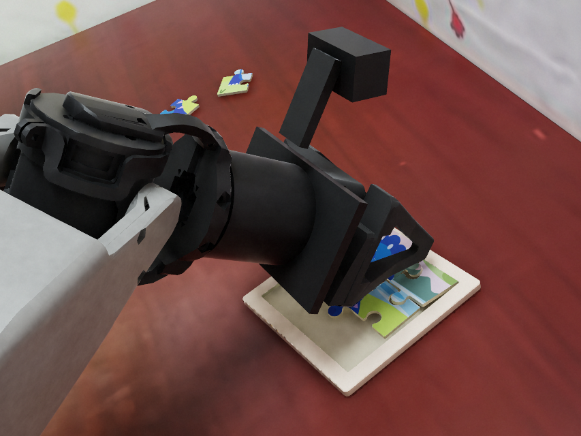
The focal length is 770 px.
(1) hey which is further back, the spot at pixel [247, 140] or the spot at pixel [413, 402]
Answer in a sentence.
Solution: Between the spot at pixel [247, 140] and the spot at pixel [413, 402], the greater distance from the camera belongs to the spot at pixel [247, 140].
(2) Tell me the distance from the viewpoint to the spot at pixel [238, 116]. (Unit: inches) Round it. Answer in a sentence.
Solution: The camera is separated from the spot at pixel [238, 116] by 27 in.
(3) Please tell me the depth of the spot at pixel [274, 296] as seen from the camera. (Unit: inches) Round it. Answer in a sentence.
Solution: The z-distance from the camera to the spot at pixel [274, 296] is 20 in.
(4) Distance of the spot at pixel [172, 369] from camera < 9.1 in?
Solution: No.
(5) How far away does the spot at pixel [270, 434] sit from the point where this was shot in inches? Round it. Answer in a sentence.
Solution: From where the picture was taken, the spot at pixel [270, 434] is about 17 in away.
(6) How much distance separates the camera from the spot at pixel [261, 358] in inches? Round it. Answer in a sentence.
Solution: The spot at pixel [261, 358] sits 18 in from the camera.
